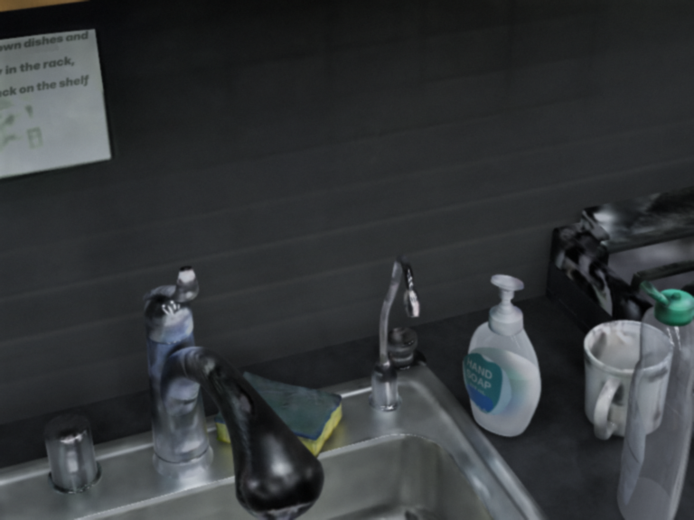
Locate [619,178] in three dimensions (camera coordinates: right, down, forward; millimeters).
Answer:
(307, -92, 1263)

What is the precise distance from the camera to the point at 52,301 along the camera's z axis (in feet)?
3.507

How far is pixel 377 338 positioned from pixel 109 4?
1.558 feet

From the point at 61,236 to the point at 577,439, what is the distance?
0.527 meters

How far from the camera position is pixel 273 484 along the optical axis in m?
0.762

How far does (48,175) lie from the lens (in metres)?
1.006

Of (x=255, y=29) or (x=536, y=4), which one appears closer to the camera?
(x=255, y=29)

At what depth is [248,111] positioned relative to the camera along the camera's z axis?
41.33 inches

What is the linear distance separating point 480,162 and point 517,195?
68 mm

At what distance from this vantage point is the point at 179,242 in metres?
1.090

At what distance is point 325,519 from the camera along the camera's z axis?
1116mm

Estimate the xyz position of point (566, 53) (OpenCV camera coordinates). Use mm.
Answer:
(225, -212, 1153)

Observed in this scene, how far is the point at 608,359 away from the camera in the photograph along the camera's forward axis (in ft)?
3.665

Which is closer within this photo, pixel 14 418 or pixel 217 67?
pixel 217 67

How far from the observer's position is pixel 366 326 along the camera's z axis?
1.229m

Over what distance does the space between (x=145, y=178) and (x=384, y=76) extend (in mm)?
249
